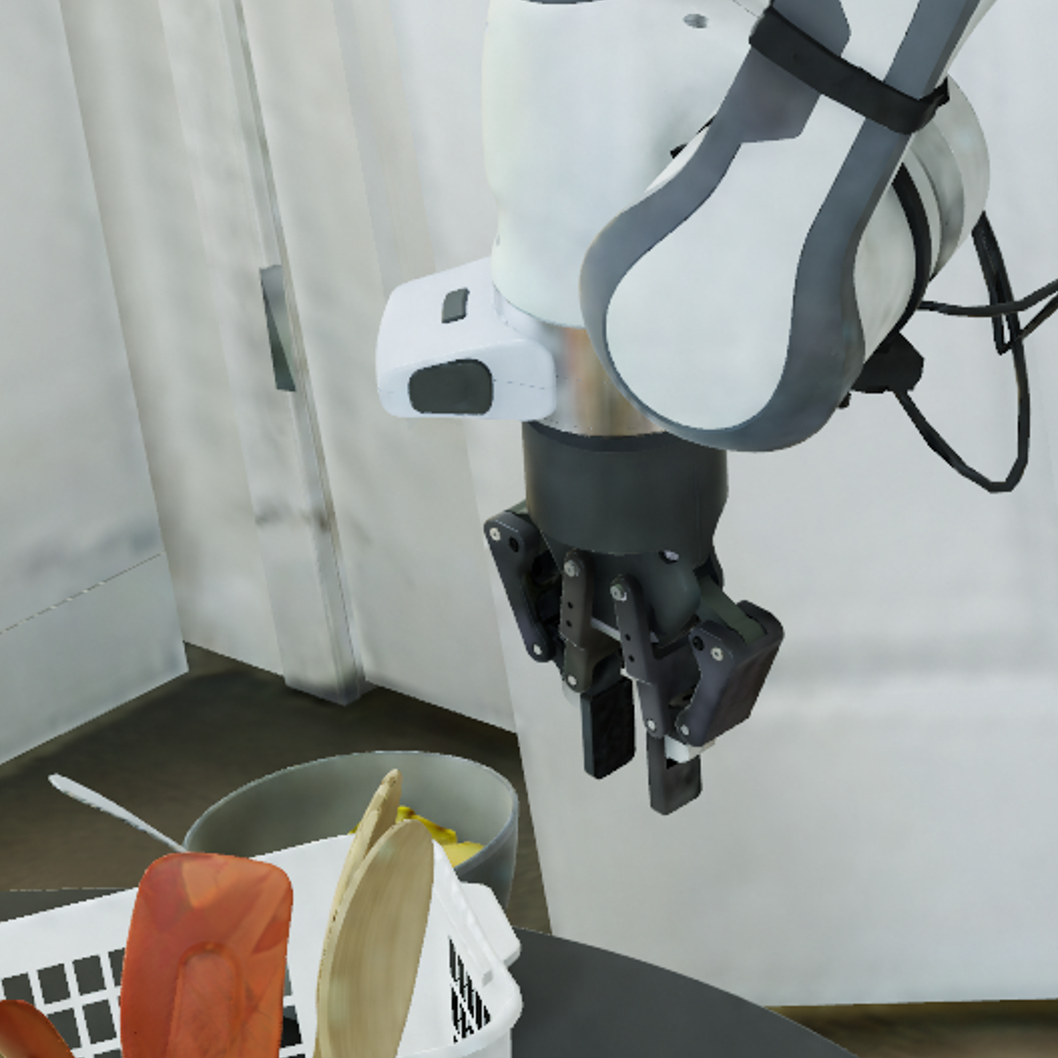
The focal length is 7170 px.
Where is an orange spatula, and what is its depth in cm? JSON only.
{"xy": [189, 934], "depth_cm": 249.2}
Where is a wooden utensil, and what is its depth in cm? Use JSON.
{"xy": [398, 866], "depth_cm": 241.4}
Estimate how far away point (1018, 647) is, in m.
4.30
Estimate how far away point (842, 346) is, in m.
2.42
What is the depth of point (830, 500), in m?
4.28
